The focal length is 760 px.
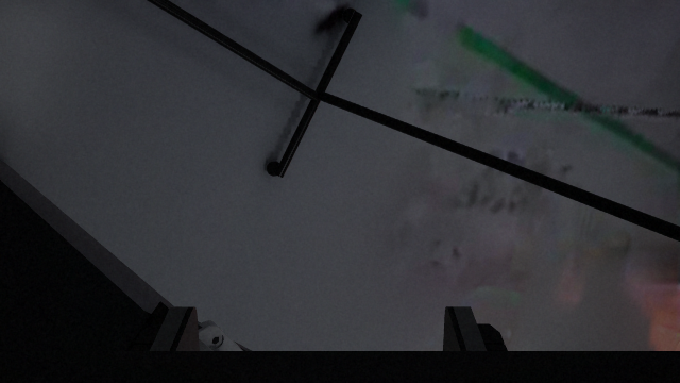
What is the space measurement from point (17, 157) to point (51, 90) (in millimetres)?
131

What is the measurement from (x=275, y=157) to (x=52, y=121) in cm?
52.0

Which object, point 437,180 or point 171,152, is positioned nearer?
point 171,152

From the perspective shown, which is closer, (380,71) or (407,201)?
(380,71)

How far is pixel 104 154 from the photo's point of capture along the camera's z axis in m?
1.433

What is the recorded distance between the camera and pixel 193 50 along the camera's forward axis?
4.868 feet

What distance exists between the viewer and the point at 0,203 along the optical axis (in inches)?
38.29

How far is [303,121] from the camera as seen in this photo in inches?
65.78

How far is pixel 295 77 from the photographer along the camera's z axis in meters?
1.674

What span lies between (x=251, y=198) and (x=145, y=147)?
0.304 meters

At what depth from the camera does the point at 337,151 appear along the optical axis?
1835 millimetres

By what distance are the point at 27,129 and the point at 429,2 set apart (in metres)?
1.009

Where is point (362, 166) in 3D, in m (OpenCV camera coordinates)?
(0.058, -0.063, 1.912)

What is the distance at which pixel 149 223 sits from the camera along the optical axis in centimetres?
155.1

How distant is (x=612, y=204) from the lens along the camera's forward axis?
1.175 m

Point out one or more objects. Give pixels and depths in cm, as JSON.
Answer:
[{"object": "black clothes rail", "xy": [554, 185], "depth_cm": 124.6}]

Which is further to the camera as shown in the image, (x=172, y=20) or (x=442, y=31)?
(x=442, y=31)

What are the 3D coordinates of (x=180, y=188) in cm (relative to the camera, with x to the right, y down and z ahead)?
(-33.1, -0.5, 157.2)
